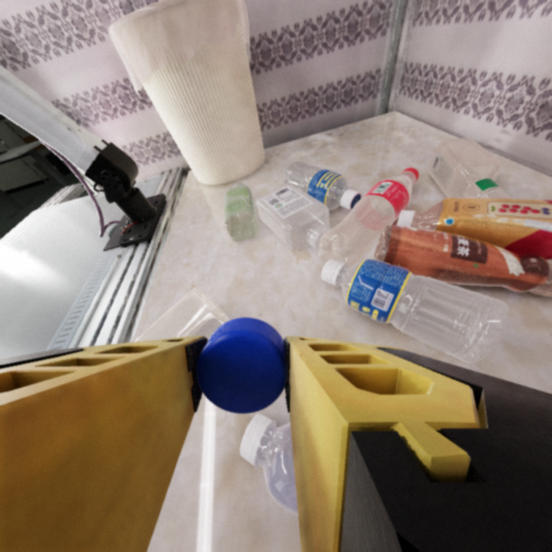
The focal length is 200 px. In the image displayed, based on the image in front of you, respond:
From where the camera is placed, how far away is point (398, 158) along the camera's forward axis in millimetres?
452

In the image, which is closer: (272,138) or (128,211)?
(128,211)

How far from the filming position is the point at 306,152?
0.575m

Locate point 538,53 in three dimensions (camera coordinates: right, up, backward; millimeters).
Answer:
(417, 354, -315)

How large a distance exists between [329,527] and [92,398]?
0.117 ft

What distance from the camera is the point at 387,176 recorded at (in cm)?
41.7

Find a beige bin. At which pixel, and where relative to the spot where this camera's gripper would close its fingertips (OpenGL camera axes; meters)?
(217,109), offset (-0.115, 0.388, -0.349)

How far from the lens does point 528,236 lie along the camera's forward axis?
0.207m

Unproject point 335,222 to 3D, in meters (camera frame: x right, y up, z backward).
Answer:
(0.108, 0.099, -0.362)

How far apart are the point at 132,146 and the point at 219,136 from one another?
401 mm

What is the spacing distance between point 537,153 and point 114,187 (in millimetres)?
790

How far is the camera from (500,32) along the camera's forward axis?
35.2cm

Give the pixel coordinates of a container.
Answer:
[135,43]

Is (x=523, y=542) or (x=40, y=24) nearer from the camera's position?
(x=523, y=542)

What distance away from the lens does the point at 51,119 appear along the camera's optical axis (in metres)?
0.331

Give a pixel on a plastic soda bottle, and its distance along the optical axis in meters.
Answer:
(341,247), 0.246 meters

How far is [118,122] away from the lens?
60.2cm

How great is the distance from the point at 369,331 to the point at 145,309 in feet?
1.108

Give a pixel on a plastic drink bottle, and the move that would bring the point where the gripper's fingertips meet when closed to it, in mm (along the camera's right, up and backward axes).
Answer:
(461, 327), offset (165, -13, -86)

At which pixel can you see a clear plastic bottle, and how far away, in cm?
[295,208], 32.4 cm

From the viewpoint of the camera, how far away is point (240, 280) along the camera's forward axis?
32.1 centimetres

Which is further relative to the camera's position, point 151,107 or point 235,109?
point 151,107
